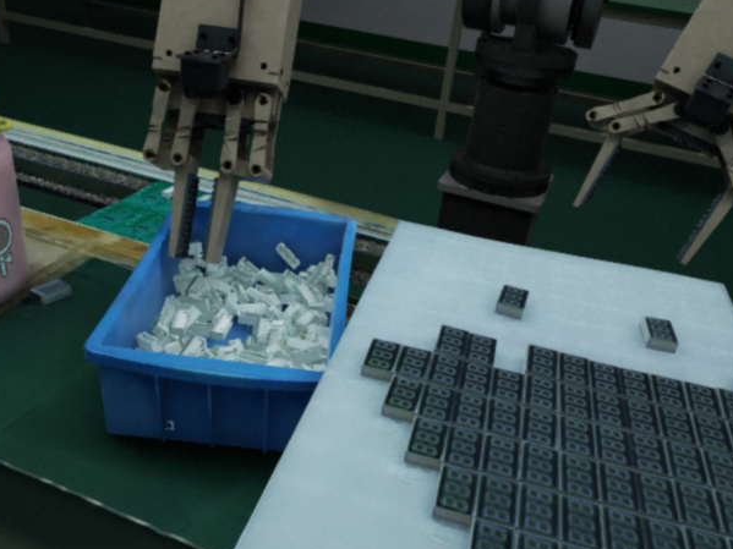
The digit display at <504, 420> — depth in millimeters? 297 mm
What's the z-distance of the spot at <510, 14> from the camera in millimeters? 812 mm
depth of the spot at <428, 230>
[millimeters] 472 mm
